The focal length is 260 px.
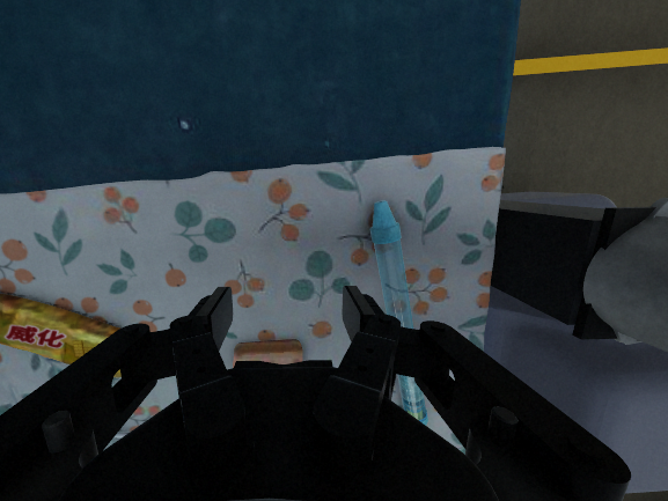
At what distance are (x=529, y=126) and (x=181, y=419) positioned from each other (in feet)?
4.40

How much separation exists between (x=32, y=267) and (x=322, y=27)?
429 millimetres

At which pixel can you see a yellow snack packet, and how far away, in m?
(67, 329), 0.264 m

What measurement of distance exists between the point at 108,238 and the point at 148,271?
0.194 feet

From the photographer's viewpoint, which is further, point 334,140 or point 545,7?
point 545,7

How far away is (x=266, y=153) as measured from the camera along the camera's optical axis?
0.924ft

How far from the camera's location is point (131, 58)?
0.23 m

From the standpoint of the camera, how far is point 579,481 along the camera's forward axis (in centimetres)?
6.0

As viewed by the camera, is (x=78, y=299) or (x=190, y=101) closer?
(x=190, y=101)

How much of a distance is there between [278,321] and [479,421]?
0.29m

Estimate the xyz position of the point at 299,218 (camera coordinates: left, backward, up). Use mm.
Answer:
(47, -306, 39)

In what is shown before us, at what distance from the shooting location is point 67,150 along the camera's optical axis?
0.24 m

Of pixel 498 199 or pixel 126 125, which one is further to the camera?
pixel 498 199

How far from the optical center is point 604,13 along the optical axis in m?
1.03

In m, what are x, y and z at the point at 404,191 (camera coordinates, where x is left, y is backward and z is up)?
(-0.074, -0.321, 0.069)

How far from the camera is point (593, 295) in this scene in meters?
0.39

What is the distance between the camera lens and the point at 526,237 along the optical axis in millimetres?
466

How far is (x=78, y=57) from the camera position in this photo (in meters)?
0.22
